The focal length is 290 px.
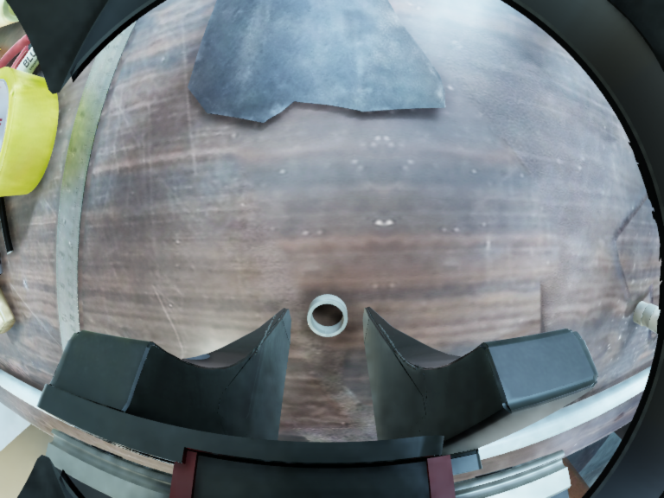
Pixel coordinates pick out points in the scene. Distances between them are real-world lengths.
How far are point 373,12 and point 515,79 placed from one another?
0.093 meters

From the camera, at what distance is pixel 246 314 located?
159mm

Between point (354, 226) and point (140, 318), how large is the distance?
150mm

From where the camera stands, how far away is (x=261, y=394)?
0.089 m

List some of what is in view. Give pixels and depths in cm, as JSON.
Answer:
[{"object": "pipe ring", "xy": [323, 330], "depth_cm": 15.3}, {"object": "thin black rod", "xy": [3, 223], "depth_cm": 14.4}, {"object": "steel ruler", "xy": [69, 239], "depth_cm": 15.0}]

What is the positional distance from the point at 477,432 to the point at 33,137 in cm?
26.5

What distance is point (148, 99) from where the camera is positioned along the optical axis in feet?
0.449

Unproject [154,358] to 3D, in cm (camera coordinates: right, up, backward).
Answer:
(-2.6, -1.6, -3.5)

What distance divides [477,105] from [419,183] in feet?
0.193

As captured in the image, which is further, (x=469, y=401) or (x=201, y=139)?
(x=201, y=139)

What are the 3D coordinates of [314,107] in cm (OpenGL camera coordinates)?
(-0.9, 7.3, -13.9)

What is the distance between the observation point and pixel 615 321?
0.161 meters

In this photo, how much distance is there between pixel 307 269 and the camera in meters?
0.154

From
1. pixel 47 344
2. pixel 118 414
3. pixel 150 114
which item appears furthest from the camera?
pixel 47 344

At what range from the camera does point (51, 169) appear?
0.143 m

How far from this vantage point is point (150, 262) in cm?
15.5

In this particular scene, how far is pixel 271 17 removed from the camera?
5.01 inches

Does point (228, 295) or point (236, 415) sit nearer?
point (236, 415)
